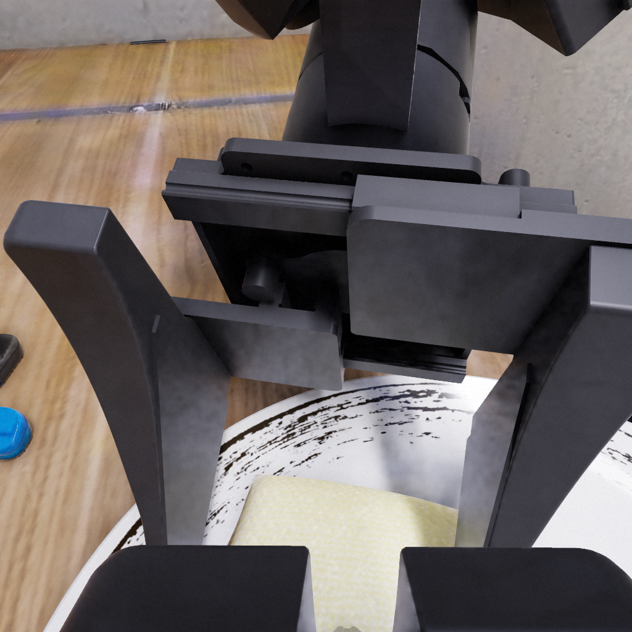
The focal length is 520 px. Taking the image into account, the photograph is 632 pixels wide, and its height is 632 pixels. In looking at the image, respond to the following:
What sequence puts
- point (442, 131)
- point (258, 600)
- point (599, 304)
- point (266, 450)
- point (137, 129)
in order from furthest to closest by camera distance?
point (137, 129)
point (266, 450)
point (442, 131)
point (599, 304)
point (258, 600)

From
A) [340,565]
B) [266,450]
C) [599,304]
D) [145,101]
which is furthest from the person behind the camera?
[145,101]

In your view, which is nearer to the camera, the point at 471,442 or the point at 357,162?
the point at 357,162

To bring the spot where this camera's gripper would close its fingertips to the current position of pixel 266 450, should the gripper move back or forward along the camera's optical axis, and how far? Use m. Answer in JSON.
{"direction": "forward", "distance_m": 0.065}

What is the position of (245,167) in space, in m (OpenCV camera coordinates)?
(-0.014, -0.030, 0.105)

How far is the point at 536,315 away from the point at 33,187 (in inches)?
15.44

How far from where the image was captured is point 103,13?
25.35 inches

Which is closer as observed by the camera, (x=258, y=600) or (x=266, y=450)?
(x=258, y=600)

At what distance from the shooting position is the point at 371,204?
0.094 meters

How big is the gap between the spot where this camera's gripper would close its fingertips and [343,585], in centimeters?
1.5

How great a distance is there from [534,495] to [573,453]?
0.53 inches

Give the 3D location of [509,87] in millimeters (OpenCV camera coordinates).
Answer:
(284, -336, 769)

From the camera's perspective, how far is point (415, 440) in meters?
0.216

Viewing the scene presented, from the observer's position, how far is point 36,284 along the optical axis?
0.106m

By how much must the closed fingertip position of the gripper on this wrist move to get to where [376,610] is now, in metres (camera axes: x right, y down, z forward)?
(0.009, -0.005, 0.006)

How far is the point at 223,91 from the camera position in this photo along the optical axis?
1.751 ft

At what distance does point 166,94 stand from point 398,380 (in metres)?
0.437

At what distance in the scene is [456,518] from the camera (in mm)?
177

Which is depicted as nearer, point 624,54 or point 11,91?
point 11,91

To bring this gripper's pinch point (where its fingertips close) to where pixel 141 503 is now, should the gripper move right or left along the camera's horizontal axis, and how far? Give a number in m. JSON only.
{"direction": "left", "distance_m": 0.053}

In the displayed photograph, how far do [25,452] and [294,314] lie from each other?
0.506 ft

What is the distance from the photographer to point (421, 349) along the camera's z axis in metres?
0.168

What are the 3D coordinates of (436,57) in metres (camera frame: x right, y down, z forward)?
(0.034, -0.073, 0.147)

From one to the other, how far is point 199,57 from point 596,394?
2.102 ft

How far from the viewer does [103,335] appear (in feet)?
0.371

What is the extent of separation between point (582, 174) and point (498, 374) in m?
0.775

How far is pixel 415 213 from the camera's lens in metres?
0.090
